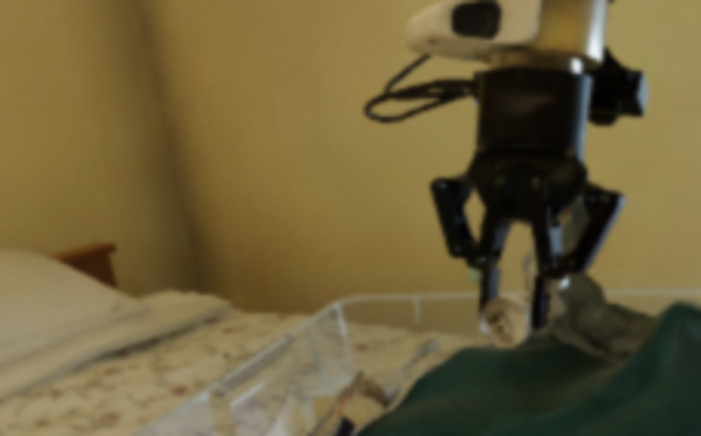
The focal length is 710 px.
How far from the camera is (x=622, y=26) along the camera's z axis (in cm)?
126.4

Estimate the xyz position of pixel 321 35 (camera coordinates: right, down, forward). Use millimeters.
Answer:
(-60, -422, 1770)

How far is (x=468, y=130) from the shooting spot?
5.038 ft

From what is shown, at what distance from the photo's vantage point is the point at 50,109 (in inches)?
80.47

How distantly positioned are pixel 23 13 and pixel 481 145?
71.40 inches

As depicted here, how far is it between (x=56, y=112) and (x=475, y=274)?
5.914ft

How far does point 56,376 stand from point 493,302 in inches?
42.72

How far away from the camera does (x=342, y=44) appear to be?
1730 mm

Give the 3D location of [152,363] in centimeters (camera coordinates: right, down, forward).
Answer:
(-36.7, 27.9, 134.8)

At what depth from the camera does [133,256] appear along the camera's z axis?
222.0cm

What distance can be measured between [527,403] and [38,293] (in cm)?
122.4

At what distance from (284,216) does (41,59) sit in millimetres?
740

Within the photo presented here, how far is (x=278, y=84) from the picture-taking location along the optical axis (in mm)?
1913

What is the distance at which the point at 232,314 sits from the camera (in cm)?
168.0

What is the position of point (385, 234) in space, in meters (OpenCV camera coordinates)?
(0.093, 0.048, 1.772)

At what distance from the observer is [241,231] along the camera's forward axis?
85.68 inches

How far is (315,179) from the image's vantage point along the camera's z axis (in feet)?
6.239
